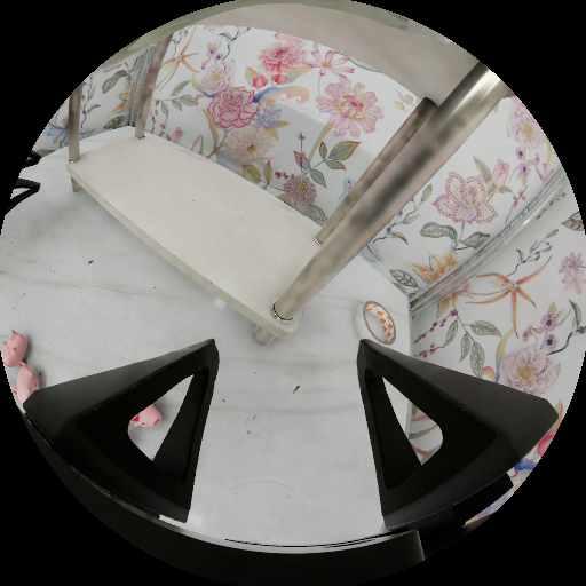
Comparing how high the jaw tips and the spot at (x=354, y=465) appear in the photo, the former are higher.
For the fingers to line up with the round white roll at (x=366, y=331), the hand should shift 0.12 meters to the right.
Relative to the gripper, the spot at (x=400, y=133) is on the right.
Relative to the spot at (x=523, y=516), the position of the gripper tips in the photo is higher.
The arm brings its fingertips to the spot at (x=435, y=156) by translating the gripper 0.08 meters to the right, 0.10 meters up and 0.02 meters forward.
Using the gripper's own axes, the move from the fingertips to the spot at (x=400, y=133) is 0.13 meters to the right, 0.17 meters up and 0.15 meters forward.
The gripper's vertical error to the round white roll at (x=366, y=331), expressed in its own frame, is 0.12 meters down.
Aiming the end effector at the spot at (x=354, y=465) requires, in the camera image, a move down.
